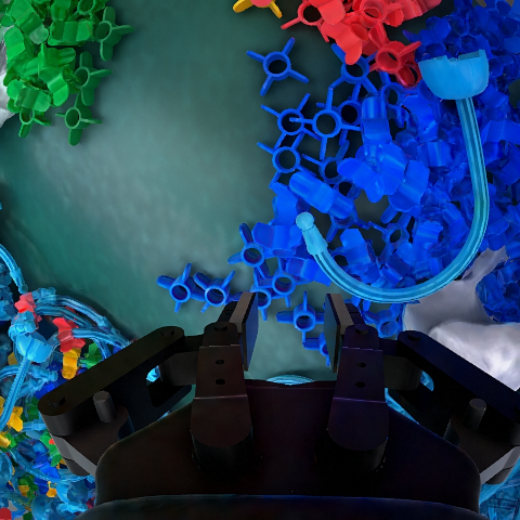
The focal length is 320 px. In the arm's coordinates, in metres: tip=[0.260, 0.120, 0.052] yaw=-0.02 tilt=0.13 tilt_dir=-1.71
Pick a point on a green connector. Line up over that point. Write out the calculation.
Green connector: at (87, 57)
Spot straight below the gripper: (294, 246)
Error right in the image ≈ -0.200 m
Error up in the image ≈ 0.174 m
Image right, in the arm's axes = (cos(yaw), sin(yaw)) = (cos(-0.02), sin(-0.02)) = (1.000, -0.020)
Image up, in the arm's axes = (-sin(yaw), cos(yaw)) = (0.020, 1.000)
Move = error right × image right + error up × image up = -0.200 × (1.000, -0.020) + 0.174 × (0.020, 1.000) = (-0.197, 0.178) m
Goal = tip + move = (0.260, 0.120) + (-0.197, 0.178) = (0.063, 0.298) m
Length of the move = √((-0.197)² + 0.178²) = 0.266 m
Lined up before the move (within 0.02 m)? 0.266 ≥ 0.02, so no
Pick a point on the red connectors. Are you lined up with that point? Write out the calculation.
Red connectors: at (333, 13)
Spot straight below the gripper: (294, 246)
Error right in the image ≈ 0.026 m
Error up in the image ≈ 0.178 m
Image right, in the arm's axes = (cos(yaw), sin(yaw)) = (cos(-0.02), sin(-0.02)) = (1.000, -0.020)
Image up, in the arm's axes = (-sin(yaw), cos(yaw)) = (0.020, 1.000)
Move = error right × image right + error up × image up = 0.026 × (1.000, -0.020) + 0.178 × (0.020, 1.000) = (0.030, 0.177) m
Goal = tip + move = (0.260, 0.120) + (0.030, 0.177) = (0.290, 0.297) m
Length of the move = √(0.030² + 0.177²) = 0.180 m
Lined up (within 0.02 m)? 0.180 ≥ 0.02, so no
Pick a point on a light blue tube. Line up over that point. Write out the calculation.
Light blue tube: at (466, 67)
Spot straight below the gripper: (294, 246)
Error right in the image ≈ 0.099 m
Error up in the image ≈ 0.131 m
Image right, in the arm's axes = (cos(yaw), sin(yaw)) = (cos(-0.02), sin(-0.02)) = (1.000, -0.020)
Image up, in the arm's axes = (-sin(yaw), cos(yaw)) = (0.020, 1.000)
Move = error right × image right + error up × image up = 0.099 × (1.000, -0.020) + 0.131 × (0.020, 1.000) = (0.102, 0.129) m
Goal = tip + move = (0.260, 0.120) + (0.102, 0.129) = (0.362, 0.249) m
Length of the move = √(0.102² + 0.129²) = 0.164 m
Lined up before the move (within 0.02 m)? 0.164 ≥ 0.02, so no
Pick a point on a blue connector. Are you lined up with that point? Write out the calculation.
Blue connector: at (173, 288)
Spot straight below the gripper: (294, 246)
Error right in the image ≈ -0.120 m
Error up in the image ≈ -0.061 m
Image right, in the arm's axes = (cos(yaw), sin(yaw)) = (cos(-0.02), sin(-0.02)) = (1.000, -0.020)
Image up, in the arm's axes = (-sin(yaw), cos(yaw)) = (0.020, 1.000)
Move = error right × image right + error up × image up = -0.120 × (1.000, -0.020) + (-0.061) × (0.020, 1.000) = (-0.121, -0.059) m
Goal = tip + move = (0.260, 0.120) + (-0.121, -0.059) = (0.139, 0.061) m
Length of the move = √((-0.121)² + (-0.059)²) = 0.135 m
Lined up (within 0.02 m)? 0.135 ≥ 0.02, so no
